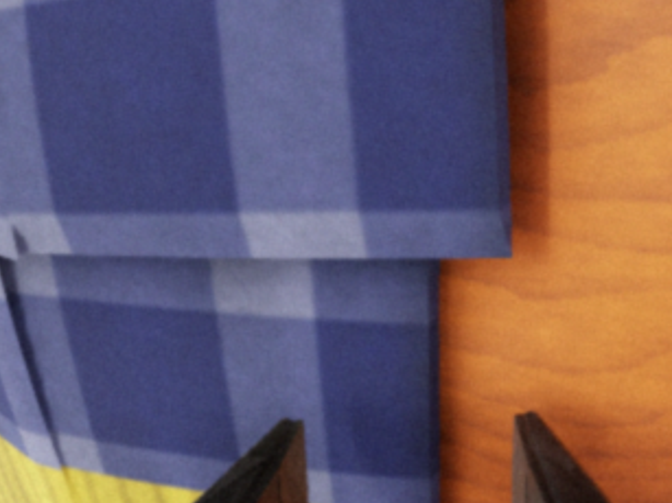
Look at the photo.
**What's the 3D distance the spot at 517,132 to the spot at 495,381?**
~3.4 cm

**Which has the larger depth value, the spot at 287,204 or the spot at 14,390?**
the spot at 14,390

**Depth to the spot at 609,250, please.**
~8.0 cm

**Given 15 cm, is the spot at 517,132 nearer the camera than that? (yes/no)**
yes

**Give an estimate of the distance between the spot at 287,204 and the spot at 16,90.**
~3.8 cm

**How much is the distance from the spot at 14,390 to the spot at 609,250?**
~9.5 cm

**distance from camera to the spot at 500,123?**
~7.0 cm

